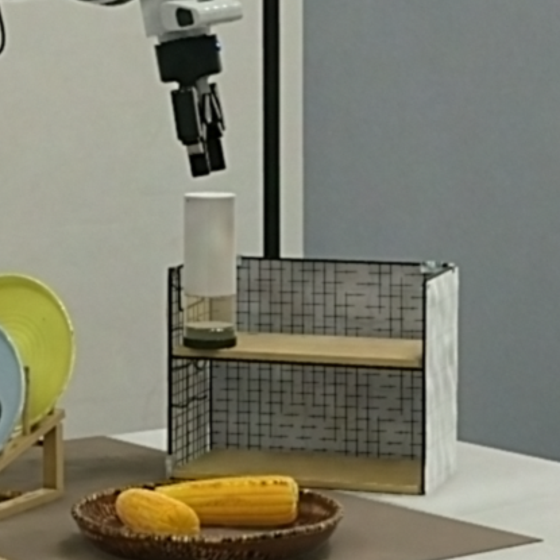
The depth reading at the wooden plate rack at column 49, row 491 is 2.87 meters.
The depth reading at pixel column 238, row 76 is 4.21 meters.
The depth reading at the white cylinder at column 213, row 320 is 2.96 meters.
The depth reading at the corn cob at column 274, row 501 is 2.67 meters.
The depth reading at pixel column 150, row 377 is 4.15 meters.
